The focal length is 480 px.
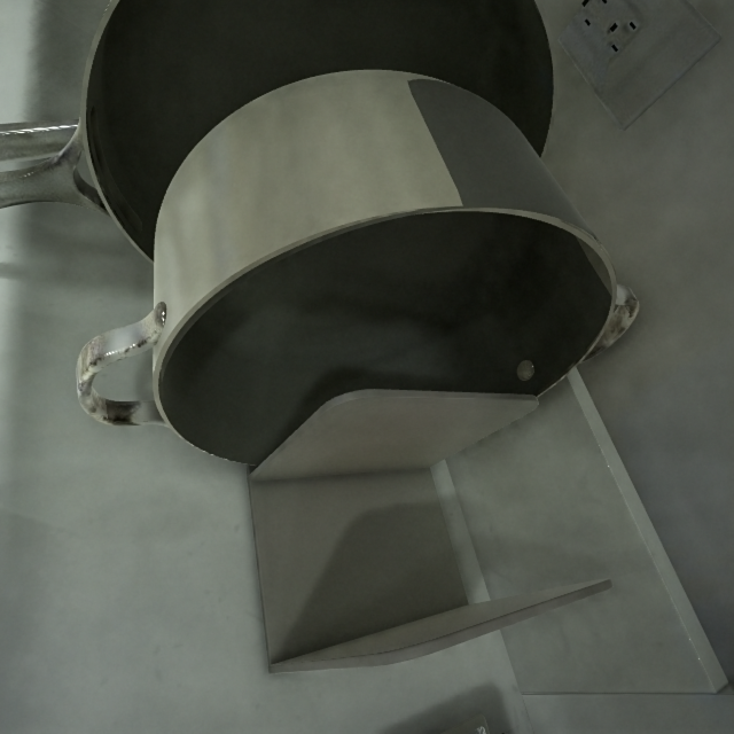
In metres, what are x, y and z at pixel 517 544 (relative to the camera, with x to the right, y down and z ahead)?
(0.124, 0.146, 0.395)

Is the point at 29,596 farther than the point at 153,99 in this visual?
No

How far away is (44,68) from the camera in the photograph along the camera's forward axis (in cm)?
45.4

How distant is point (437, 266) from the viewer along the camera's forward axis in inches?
15.46

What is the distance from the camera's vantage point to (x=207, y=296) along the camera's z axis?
0.19 meters

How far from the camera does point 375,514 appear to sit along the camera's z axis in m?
0.39

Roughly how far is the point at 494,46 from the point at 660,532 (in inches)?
13.74

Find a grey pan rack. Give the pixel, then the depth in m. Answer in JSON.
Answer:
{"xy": [354, 592], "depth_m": 0.352}

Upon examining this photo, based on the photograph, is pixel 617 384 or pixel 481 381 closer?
pixel 617 384

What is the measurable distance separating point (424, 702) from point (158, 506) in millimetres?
234

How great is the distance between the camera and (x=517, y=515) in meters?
0.40

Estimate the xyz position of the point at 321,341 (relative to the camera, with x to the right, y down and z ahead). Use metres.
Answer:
(-0.041, -0.023, 0.436)

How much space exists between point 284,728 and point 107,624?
0.12 m

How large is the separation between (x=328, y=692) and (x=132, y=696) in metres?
0.12

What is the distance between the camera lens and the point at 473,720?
1.160 feet

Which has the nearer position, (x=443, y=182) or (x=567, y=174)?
(x=443, y=182)

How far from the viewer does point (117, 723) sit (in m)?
0.26

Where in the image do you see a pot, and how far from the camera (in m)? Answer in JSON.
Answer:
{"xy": [458, 275], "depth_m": 0.408}

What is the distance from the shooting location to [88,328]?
13.88 inches
